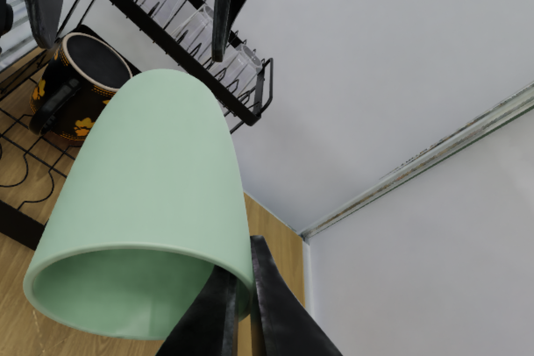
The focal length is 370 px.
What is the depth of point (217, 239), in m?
0.111
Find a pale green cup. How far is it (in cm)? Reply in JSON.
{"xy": [109, 231], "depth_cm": 10.1}
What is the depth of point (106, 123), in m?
0.141
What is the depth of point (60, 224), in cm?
11.0
